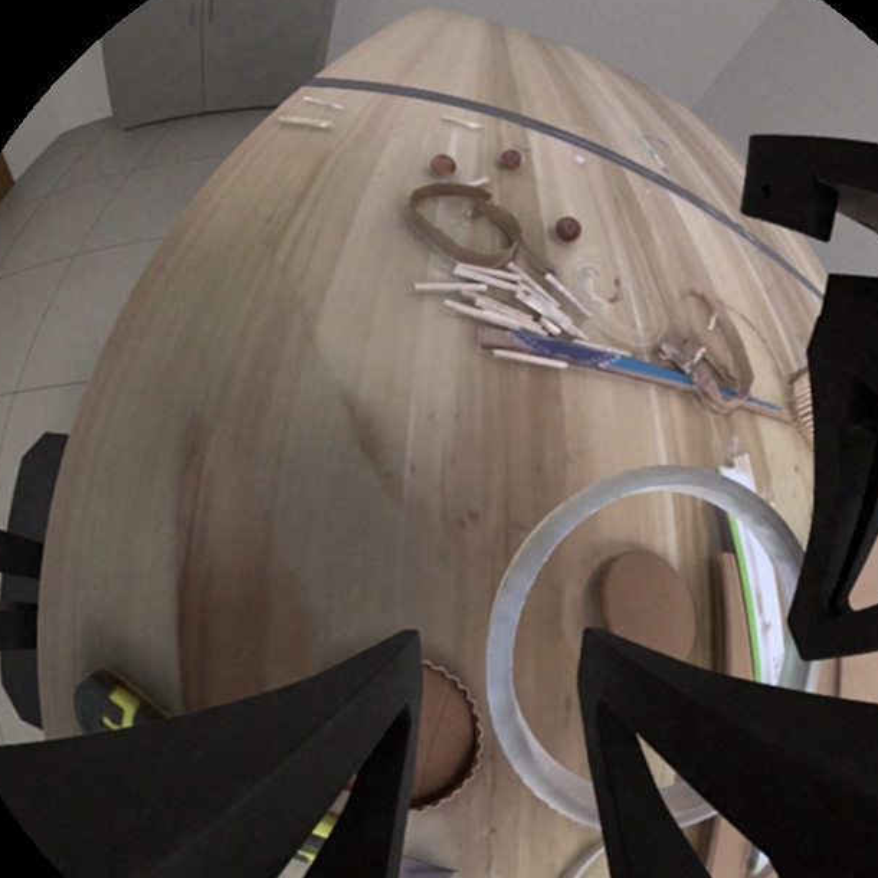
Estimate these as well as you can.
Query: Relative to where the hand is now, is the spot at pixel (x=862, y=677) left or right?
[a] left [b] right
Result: [b] right
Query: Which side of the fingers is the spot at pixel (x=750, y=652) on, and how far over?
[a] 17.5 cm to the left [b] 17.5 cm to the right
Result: [b] 17.5 cm to the right
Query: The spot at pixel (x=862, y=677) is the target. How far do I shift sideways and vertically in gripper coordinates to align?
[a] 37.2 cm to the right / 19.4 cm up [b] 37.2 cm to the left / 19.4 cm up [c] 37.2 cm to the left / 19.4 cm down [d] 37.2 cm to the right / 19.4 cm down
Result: [d] 37.2 cm to the right / 19.4 cm down
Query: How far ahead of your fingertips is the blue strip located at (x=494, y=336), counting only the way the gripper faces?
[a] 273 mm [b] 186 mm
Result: [b] 186 mm
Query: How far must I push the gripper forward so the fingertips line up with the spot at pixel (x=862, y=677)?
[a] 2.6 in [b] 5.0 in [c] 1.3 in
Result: [b] 5.0 in
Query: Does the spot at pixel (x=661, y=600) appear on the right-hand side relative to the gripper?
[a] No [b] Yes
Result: [b] Yes
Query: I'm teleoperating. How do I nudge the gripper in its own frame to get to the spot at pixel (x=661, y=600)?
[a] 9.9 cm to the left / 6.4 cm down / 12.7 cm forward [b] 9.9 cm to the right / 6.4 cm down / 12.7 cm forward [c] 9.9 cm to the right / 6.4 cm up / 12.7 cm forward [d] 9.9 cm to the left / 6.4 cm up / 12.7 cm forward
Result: [b] 9.9 cm to the right / 6.4 cm down / 12.7 cm forward
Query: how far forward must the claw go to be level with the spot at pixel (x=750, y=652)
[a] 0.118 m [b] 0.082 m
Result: [a] 0.118 m
